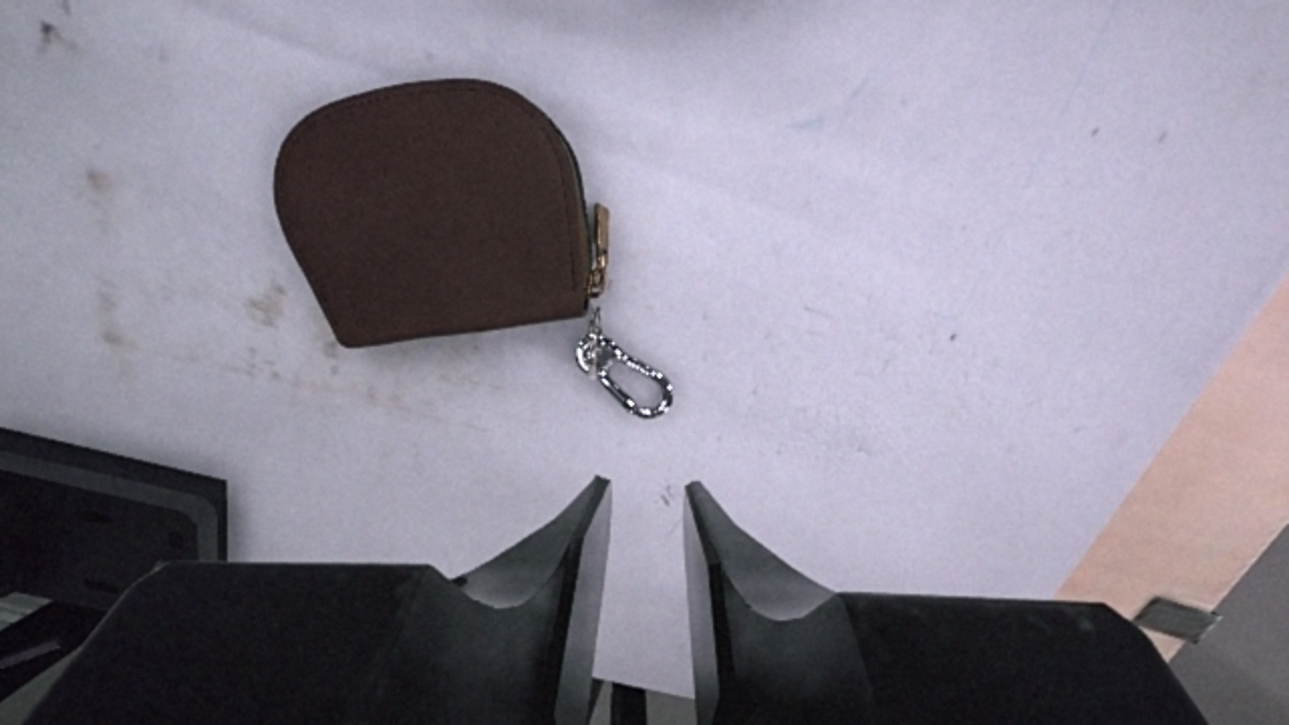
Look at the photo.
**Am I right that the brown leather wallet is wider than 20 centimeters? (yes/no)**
No.

